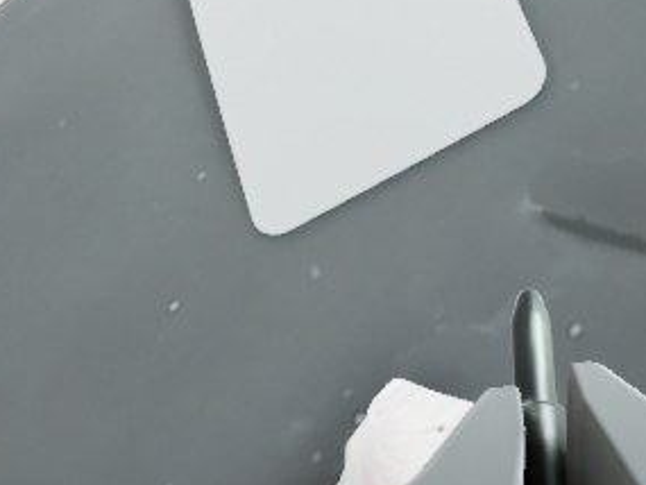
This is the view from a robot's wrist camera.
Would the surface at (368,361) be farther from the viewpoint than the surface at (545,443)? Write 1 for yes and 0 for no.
1
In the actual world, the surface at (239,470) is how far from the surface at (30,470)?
5.1cm
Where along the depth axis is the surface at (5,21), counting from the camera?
40.0cm
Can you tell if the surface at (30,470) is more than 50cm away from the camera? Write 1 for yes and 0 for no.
0
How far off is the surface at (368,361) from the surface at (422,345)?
1.2cm
